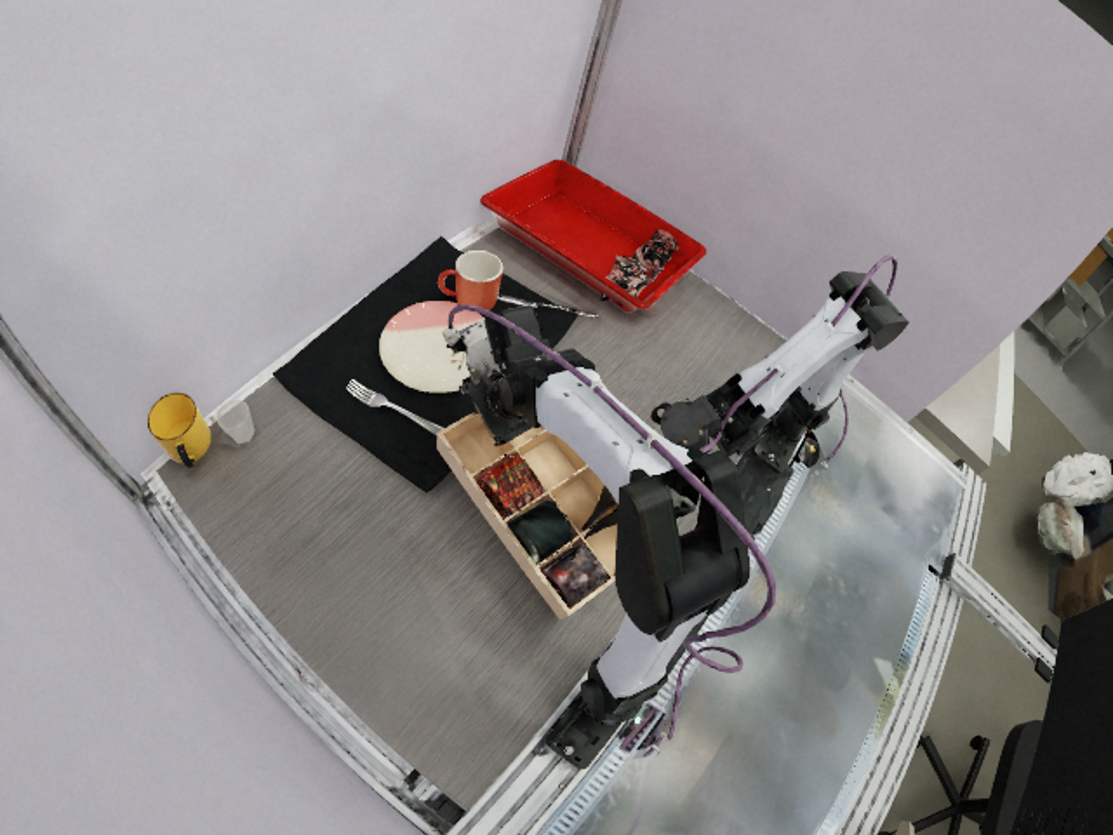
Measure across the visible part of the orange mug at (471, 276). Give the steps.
Actual span ≈ 10.5 cm
Edges: (443, 271), (500, 283)
Apparent span = √((500 − 443)² + (283 − 271)²) = 58 px
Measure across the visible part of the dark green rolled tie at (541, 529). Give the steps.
Actual span ≈ 6.6 cm
Edges: (528, 511), (557, 551)
Apparent span = √((557 − 528)² + (551 − 511)²) = 49 px
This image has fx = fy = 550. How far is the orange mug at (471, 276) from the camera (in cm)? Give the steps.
Distance from the camera = focal length × actual span / apparent span = 550 × 10.5 / 58 = 99.6 cm
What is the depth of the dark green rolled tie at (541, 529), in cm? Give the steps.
Distance from the camera = focal length × actual span / apparent span = 550 × 6.6 / 49 = 74.1 cm
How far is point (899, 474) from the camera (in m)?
1.033
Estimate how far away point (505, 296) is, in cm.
107.1
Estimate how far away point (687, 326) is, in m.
1.131
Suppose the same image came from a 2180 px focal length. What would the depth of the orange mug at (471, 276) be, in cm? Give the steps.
Distance from the camera = focal length × actual span / apparent span = 2180 × 10.5 / 58 = 394.7 cm
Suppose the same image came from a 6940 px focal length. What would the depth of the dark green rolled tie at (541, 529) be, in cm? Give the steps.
Distance from the camera = focal length × actual span / apparent span = 6940 × 6.6 / 49 = 934.8 cm
